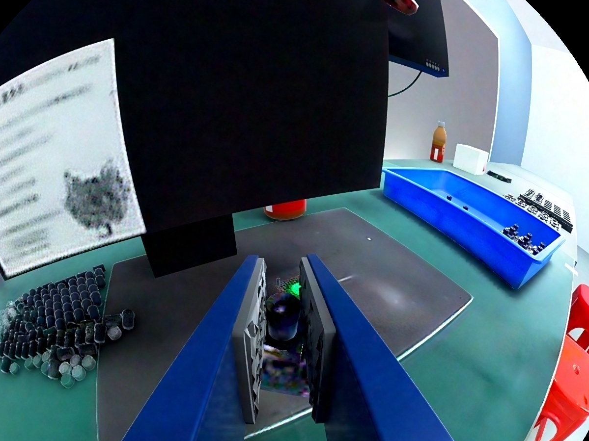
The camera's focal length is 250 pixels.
| the blue tray near (518, 262) approach depth from the jaw tips | 5 inches |
| L/R of the blue tray near (518, 262) w.r.t. gripper | right |
